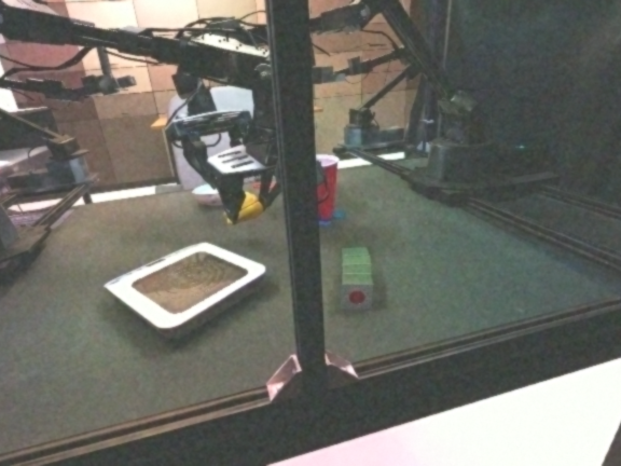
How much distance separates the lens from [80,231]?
0.701 m

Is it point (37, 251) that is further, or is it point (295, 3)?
point (37, 251)

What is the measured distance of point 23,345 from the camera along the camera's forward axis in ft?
1.270

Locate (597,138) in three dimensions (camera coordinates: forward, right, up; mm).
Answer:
(643, 506, 167)

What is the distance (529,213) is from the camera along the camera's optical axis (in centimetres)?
66.1

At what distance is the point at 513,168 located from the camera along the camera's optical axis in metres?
0.771

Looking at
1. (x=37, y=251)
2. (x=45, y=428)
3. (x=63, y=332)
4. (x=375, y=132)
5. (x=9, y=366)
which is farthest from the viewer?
(x=375, y=132)

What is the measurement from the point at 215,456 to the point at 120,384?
0.123 m

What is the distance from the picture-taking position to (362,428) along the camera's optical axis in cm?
36.5

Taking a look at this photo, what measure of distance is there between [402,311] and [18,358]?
1.421ft

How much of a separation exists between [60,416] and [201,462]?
0.448 feet

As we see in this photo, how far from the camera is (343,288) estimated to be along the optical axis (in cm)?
40.7

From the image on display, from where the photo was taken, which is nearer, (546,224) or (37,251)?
(546,224)

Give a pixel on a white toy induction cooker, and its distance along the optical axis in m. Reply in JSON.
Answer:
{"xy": [176, 310], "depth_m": 0.380}

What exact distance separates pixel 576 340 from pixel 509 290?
0.293 ft

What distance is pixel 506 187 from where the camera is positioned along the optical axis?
706 mm

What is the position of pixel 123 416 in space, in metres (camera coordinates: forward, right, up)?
(0.297, -0.164, -0.161)

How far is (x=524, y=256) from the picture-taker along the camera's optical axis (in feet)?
1.692
